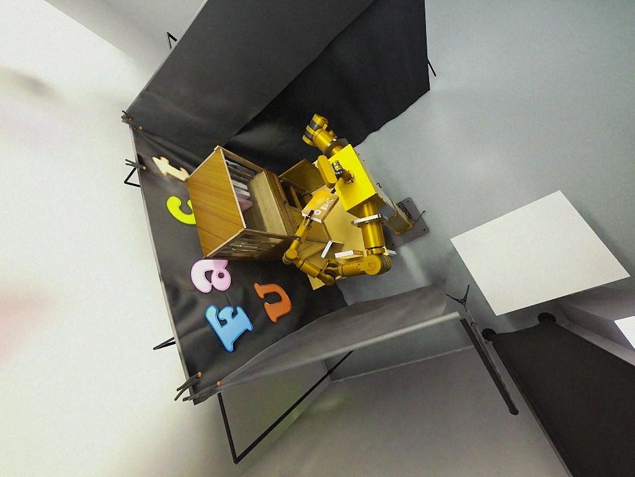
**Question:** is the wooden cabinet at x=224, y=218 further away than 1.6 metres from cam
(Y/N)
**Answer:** N

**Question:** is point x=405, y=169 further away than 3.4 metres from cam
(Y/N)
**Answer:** N

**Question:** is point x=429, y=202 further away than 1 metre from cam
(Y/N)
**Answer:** Y

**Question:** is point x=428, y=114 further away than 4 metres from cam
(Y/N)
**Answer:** N

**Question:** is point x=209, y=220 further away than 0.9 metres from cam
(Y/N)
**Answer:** Y

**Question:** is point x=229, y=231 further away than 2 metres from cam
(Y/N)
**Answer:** N

